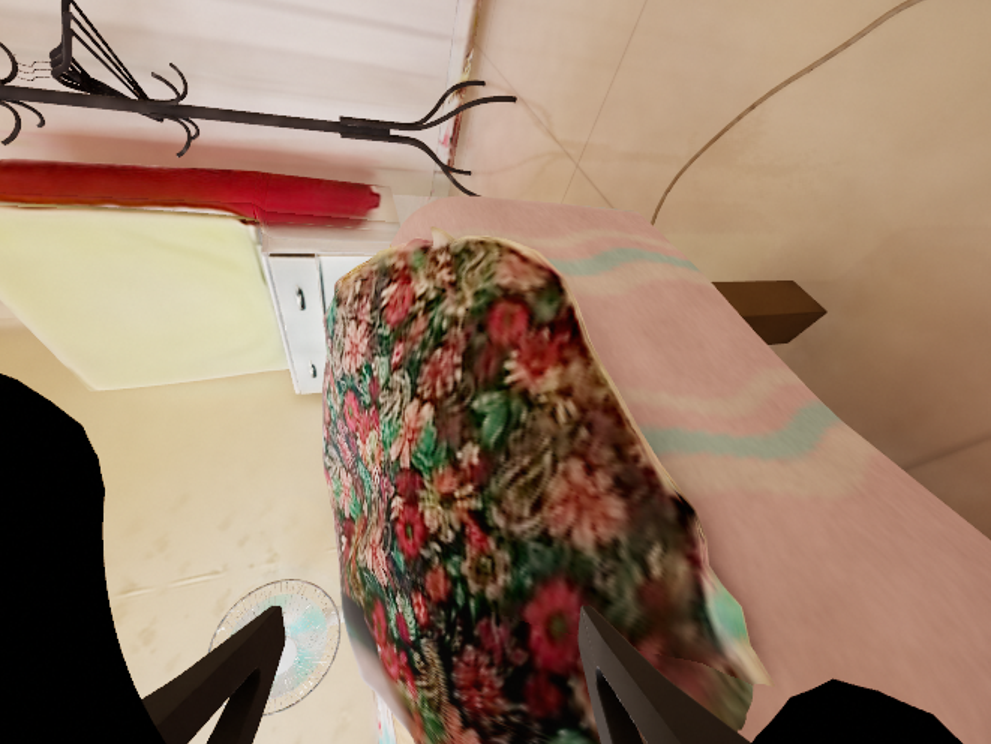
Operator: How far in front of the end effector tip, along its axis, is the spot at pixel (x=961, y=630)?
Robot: 17 mm.
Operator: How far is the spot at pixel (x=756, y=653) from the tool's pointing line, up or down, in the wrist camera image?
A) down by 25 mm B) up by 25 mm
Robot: A) down by 25 mm
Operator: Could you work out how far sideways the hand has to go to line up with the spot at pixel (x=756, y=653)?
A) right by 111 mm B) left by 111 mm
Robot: A) right by 111 mm
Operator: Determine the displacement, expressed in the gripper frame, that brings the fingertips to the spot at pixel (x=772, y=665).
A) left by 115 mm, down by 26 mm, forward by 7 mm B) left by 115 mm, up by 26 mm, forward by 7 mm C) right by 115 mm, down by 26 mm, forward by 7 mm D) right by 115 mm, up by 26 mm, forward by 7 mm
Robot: C) right by 115 mm, down by 26 mm, forward by 7 mm
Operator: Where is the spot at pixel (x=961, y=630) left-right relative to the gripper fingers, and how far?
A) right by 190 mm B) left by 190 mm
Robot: A) right by 190 mm
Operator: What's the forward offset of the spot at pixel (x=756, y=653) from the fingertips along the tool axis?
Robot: 10 mm.
